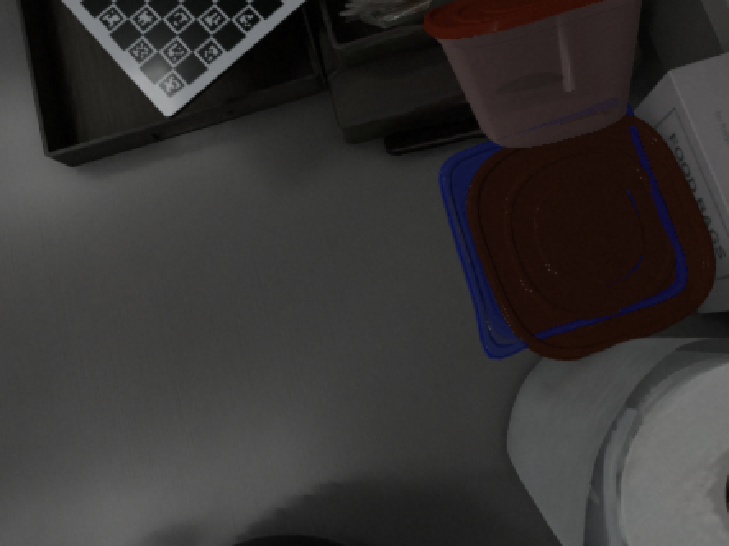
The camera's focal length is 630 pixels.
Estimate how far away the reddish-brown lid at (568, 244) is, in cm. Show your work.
True size: about 16.9 cm
Endpoints: (484, 272), (695, 202)
Size in the image = sqrt((695 - 484)^2 + (272 - 202)^2) = 222 px
Depth = focal length * true size / size in the image = 630 * 16.9 / 222 = 48.0 cm
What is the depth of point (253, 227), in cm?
58.2
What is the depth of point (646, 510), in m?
0.263
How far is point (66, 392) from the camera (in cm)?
56.2
